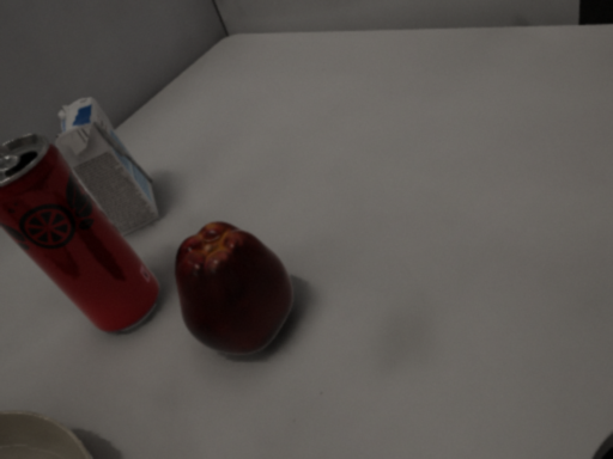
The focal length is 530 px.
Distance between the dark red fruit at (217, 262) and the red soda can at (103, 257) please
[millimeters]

Going straight from the dark red fruit at (217, 262) to the red soda can at (103, 257) covers 101 millimeters.

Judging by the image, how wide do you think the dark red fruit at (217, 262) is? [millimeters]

To grasp the dark red fruit at (217, 262), the gripper must open about 82 millimeters.

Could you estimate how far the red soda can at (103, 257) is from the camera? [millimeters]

The red soda can at (103, 257) sits 355 millimeters from the camera.

